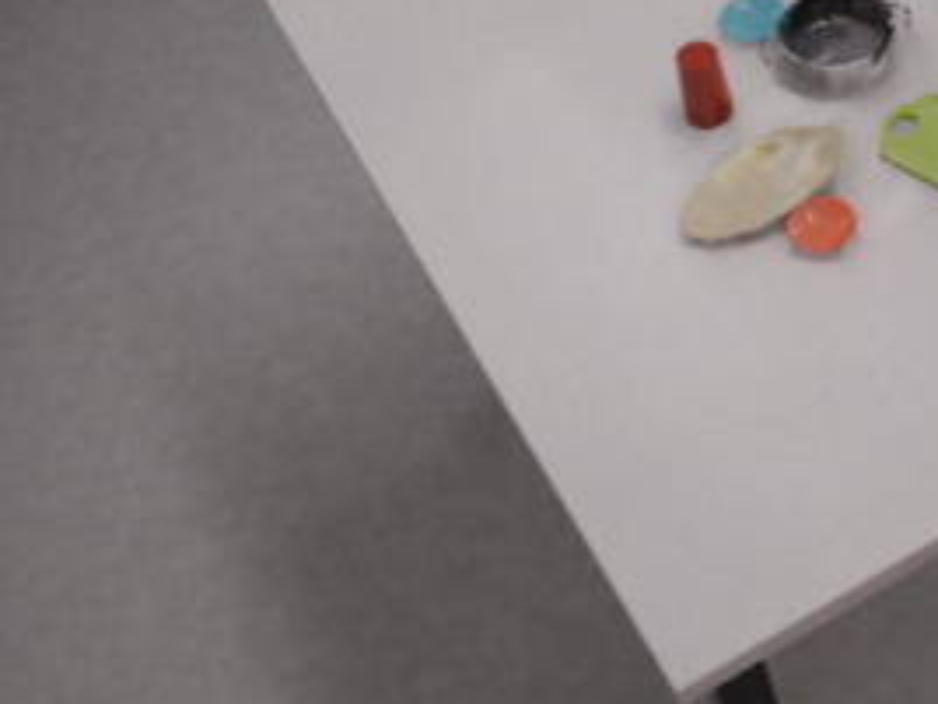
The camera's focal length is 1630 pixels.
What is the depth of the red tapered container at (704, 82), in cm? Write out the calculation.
Real size ≈ 7.4 cm
Opposite edges: (699, 42), (711, 128)
Size in the image = sqrt((711 - 699)^2 + (128 - 42)^2) = 87 px
Depth = focal length * real size / size in the image = 1630 * 7.4 / 87 = 138.6 cm
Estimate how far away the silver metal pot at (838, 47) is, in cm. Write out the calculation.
Real size ≈ 9.8 cm
Opposite edges: (787, 10), (888, 61)
Size in the image = sqrt((888 - 787)^2 + (61 - 10)^2) = 113 px
Depth = focal length * real size / size in the image = 1630 * 9.8 / 113 = 141.4 cm
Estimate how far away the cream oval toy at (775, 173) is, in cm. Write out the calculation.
Real size ≈ 15.1 cm
Opposite edges: (686, 231), (842, 131)
Size in the image = sqrt((842 - 686)^2 + (231 - 131)^2) = 185 px
Depth = focal length * real size / size in the image = 1630 * 15.1 / 185 = 133.0 cm
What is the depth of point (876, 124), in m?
1.316
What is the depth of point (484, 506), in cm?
204.3
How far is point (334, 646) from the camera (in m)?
1.961
